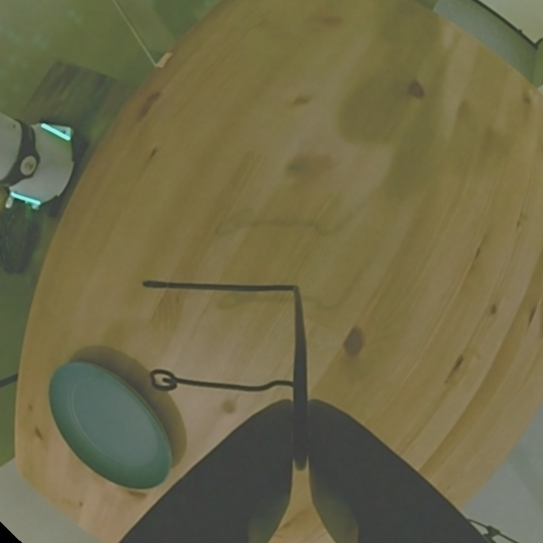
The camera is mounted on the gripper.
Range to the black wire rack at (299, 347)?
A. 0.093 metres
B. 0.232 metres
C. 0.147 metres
A
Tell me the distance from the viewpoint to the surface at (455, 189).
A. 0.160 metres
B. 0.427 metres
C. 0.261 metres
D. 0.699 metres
C
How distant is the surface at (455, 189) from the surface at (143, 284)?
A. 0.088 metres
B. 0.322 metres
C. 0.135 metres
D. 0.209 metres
B
